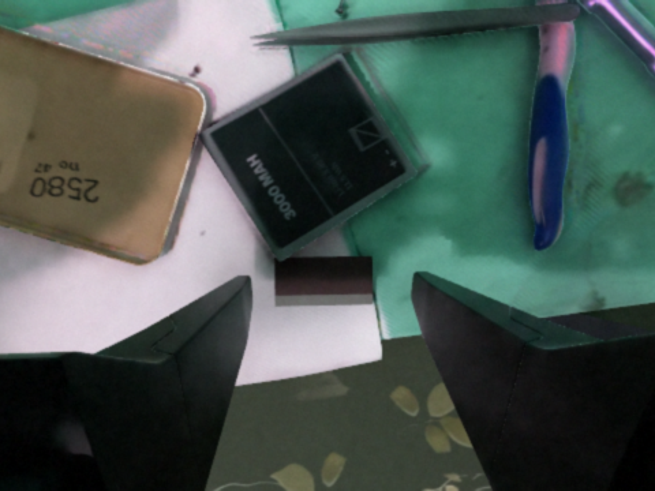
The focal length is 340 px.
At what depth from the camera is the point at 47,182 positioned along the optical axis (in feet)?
0.473

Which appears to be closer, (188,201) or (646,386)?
(646,386)

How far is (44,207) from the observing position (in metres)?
0.144

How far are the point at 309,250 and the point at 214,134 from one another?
63 mm

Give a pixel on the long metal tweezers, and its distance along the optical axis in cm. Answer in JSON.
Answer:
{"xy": [307, 36], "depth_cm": 14.3}

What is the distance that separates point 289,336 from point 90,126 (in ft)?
0.413

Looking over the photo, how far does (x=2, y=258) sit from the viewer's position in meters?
0.144

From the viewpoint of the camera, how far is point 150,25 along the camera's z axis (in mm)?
149

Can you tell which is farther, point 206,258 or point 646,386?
point 206,258

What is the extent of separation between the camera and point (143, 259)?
14.5cm

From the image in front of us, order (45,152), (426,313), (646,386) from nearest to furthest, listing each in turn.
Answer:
1. (646,386)
2. (426,313)
3. (45,152)

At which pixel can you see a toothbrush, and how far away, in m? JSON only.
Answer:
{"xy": [554, 134], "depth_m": 0.147}

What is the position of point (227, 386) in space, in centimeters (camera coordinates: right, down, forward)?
(-2.5, 3.5, 8.5)

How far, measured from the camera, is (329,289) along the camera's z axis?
0.148m

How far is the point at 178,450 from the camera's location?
0.061 meters

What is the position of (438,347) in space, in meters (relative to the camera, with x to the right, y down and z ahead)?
(0.031, 0.028, 0.094)

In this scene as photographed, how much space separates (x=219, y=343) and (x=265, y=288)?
71mm

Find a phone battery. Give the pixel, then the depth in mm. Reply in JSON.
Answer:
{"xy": [319, 160], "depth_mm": 145}

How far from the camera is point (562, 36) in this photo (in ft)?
0.481

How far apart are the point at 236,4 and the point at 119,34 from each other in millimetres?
53
